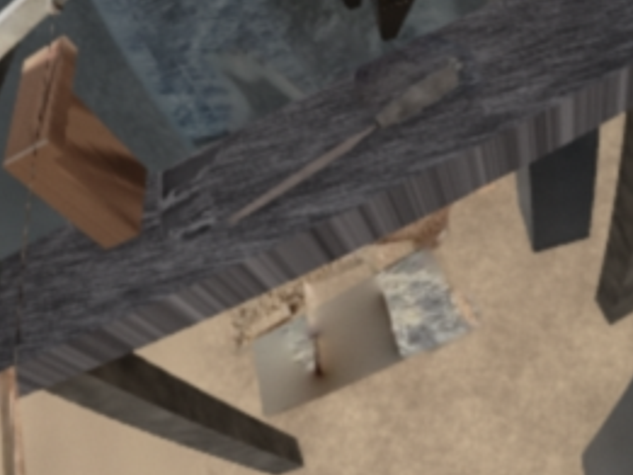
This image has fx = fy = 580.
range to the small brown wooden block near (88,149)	0.49 m
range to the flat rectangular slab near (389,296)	1.33 m
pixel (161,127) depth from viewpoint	1.33 m
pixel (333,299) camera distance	1.38 m
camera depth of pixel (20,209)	1.45 m
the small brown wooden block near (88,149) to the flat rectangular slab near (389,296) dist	0.95 m
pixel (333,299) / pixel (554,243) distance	0.53 m
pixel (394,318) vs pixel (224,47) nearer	Pixel (224,47)
